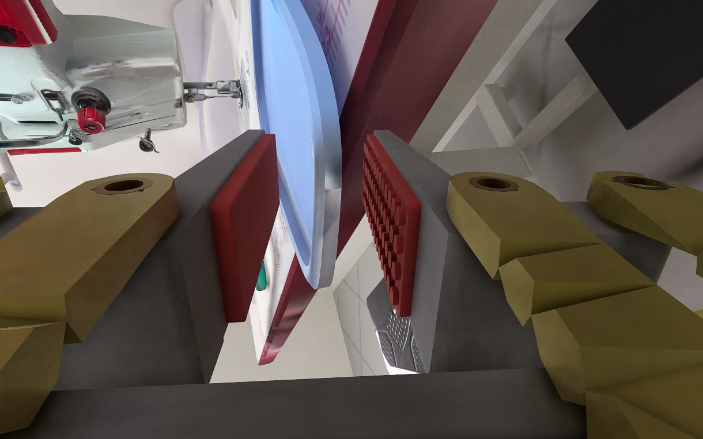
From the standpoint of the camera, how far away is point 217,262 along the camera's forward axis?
0.185ft

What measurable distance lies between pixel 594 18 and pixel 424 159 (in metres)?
0.820

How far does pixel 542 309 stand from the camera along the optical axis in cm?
2.6

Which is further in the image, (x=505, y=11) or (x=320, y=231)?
(x=505, y=11)

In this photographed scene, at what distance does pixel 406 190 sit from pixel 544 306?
0.119 feet

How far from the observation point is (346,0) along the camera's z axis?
0.106m

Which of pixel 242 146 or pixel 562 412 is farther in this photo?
pixel 242 146

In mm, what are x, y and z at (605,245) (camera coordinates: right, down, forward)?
(21, 2, 31)

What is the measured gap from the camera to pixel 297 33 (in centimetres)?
11.2

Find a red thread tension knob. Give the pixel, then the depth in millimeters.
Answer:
(98, 120), 273 millimeters

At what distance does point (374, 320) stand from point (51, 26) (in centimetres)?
90.2

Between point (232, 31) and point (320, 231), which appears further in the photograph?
point (232, 31)

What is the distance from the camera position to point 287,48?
139 mm

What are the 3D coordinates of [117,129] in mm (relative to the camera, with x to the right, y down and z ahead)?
(-212, -81, 333)

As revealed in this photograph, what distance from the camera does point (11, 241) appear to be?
30mm

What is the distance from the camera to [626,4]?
62.2 cm

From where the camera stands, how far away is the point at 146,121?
1.123ft

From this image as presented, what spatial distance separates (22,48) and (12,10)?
0.090ft
